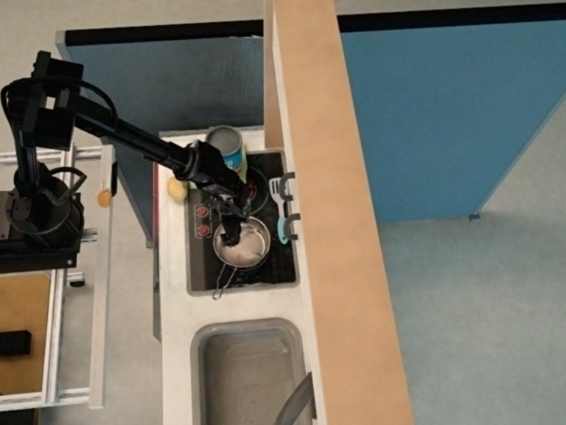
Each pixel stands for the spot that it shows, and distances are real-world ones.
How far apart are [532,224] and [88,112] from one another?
1.55 metres

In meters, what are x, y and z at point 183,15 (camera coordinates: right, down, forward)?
(-0.380, -0.751, 2.155)

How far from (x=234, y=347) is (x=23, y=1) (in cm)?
181.0

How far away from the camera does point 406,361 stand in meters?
1.60

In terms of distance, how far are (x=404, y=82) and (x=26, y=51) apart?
1517mm

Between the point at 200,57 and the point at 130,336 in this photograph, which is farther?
the point at 130,336

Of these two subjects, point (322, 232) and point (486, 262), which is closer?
point (322, 232)

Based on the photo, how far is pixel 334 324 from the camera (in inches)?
20.17

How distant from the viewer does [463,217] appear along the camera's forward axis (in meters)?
1.81

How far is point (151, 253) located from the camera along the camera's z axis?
5.661 feet

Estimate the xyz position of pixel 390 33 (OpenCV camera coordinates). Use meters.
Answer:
(0.194, -0.324, 1.026)

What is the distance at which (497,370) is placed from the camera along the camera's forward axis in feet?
5.25

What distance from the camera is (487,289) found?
1.71 m

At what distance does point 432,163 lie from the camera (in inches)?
58.01

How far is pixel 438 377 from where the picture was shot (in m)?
1.59

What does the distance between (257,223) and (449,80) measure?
51.4 cm

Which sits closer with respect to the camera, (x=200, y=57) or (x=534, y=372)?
(x=200, y=57)
